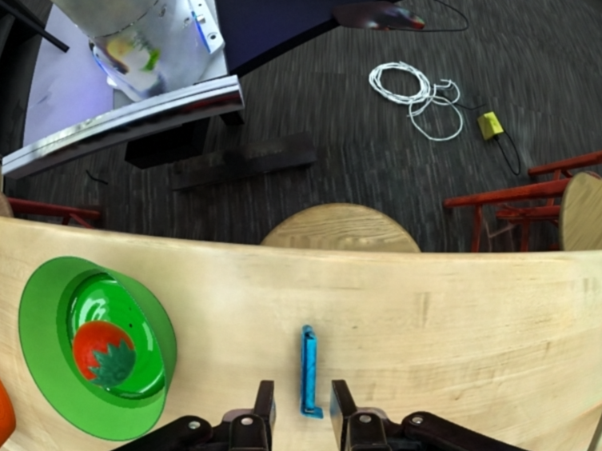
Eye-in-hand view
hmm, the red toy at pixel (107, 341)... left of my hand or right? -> left
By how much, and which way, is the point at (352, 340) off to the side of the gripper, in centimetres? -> right: 3.4
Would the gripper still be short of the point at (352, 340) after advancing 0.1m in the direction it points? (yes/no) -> no
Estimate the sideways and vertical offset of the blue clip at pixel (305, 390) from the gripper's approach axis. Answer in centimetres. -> right: 0.4 and down: 1.5
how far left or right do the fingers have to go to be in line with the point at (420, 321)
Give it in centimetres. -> right: 8.1
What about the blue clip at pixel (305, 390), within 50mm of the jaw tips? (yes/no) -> yes
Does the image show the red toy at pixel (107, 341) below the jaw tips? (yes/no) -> no
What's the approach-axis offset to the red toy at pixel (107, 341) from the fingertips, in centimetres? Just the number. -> 1.1
